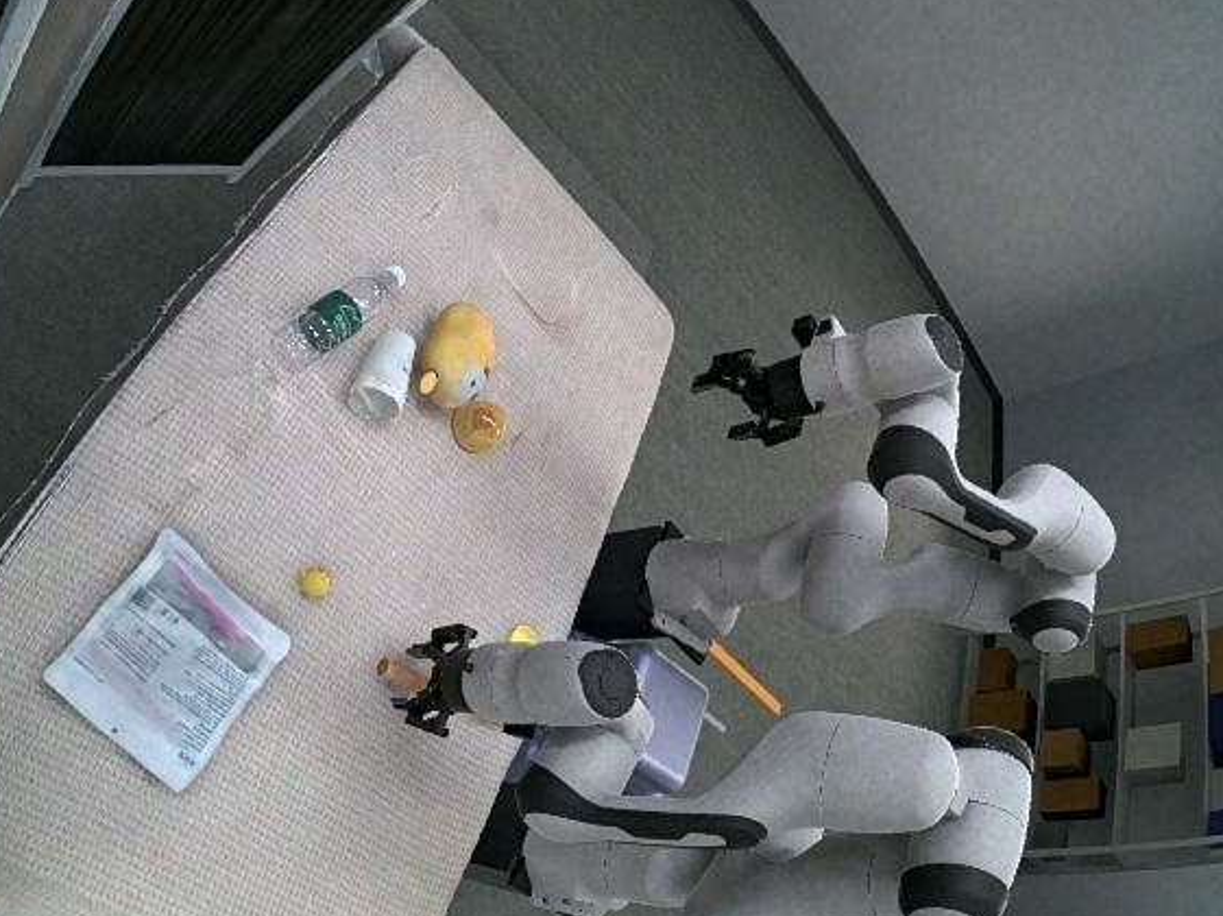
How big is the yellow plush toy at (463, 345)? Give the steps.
Actual span ≈ 14.5 cm
Edge pixels: (438, 403), (479, 309)
Span in pixels = √((479 - 438)² + (403 - 309)²) = 103 px
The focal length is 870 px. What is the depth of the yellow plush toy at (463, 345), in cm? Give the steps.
Depth = focal length · actual span / span in pixels = 870 · 14.5 / 103 = 122.5 cm
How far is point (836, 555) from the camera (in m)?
1.145
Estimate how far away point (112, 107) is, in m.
1.388
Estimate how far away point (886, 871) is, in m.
0.706
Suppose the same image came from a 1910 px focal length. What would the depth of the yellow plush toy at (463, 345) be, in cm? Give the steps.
Depth = focal length · actual span / span in pixels = 1910 · 14.5 / 103 = 268.9 cm
